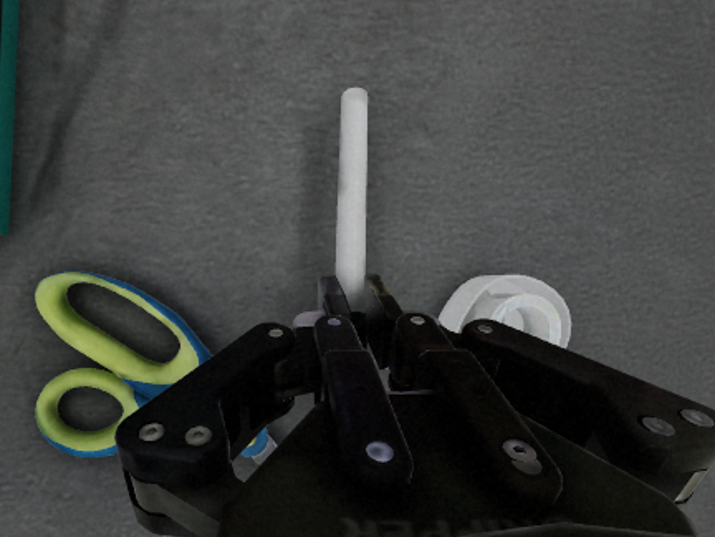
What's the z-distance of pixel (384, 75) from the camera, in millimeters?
214 millimeters, roughly.

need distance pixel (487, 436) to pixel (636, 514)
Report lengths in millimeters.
About 25 millimeters, straight-line.

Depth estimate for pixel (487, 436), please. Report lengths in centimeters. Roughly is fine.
The depth is 8 centimeters.

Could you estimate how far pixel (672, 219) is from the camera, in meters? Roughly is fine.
Its depth is about 0.26 meters.

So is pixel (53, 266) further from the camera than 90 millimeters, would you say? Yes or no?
Yes

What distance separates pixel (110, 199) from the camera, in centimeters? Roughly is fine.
Roughly 18 centimeters.

